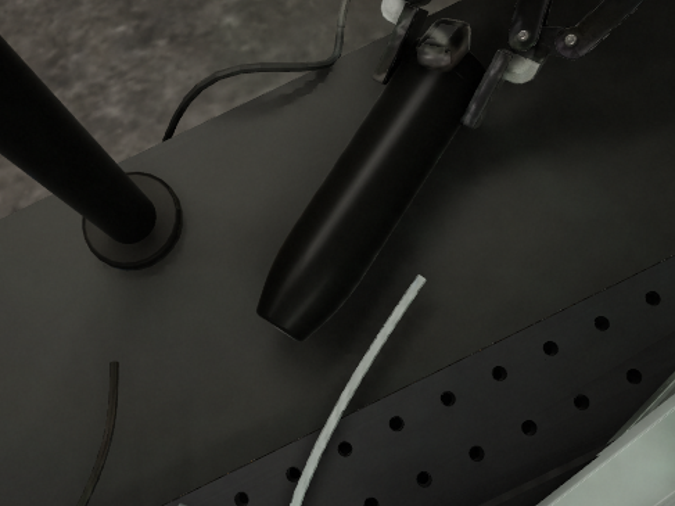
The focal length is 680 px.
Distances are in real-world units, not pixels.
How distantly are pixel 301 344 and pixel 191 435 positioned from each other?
6.8 cm

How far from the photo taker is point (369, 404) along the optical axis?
307 millimetres

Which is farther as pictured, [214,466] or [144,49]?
[144,49]

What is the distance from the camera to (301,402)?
1.061ft

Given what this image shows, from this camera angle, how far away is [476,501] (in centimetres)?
29.7

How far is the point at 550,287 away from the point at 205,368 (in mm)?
170

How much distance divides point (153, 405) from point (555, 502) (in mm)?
182

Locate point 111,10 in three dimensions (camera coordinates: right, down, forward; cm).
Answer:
(-47.9, -51.5, 139.0)

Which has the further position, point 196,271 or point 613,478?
point 196,271

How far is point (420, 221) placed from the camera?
0.340m

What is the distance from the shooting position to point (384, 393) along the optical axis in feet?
1.060

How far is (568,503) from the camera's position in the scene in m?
0.260

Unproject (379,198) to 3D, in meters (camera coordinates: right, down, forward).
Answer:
(0.018, -0.023, 0.292)

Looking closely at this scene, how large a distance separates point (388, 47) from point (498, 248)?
0.110 meters

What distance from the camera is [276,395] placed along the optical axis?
0.324 m

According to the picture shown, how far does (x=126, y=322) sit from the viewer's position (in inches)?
13.16

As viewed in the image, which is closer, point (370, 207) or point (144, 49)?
point (370, 207)
